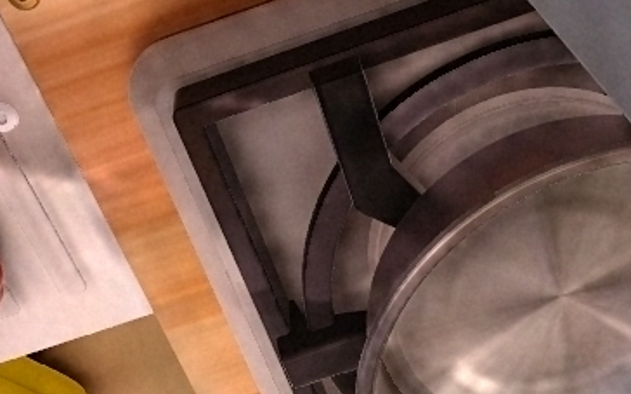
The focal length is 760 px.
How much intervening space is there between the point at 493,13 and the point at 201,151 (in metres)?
0.064

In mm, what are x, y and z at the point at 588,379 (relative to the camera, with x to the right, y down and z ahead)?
(64, 43, 180)

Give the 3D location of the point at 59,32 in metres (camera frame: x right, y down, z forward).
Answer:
(-0.056, -0.036, 0.166)

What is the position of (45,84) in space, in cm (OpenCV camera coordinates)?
(-6.1, -2.5, 17.1)

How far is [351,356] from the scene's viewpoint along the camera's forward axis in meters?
0.173

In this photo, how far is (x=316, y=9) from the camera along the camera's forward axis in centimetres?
16.0

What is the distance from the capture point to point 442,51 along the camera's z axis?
0.163 m

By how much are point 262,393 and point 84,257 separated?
0.199 ft

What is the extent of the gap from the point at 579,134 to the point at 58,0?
0.111 meters

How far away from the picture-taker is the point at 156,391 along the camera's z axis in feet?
1.105

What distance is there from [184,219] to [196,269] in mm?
20

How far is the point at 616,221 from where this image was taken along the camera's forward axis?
16.1cm

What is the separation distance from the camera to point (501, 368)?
17.6 centimetres

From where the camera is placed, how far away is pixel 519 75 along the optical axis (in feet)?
0.548

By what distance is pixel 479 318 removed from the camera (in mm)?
169

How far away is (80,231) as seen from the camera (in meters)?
0.188

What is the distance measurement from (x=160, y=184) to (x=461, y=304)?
7.7 cm
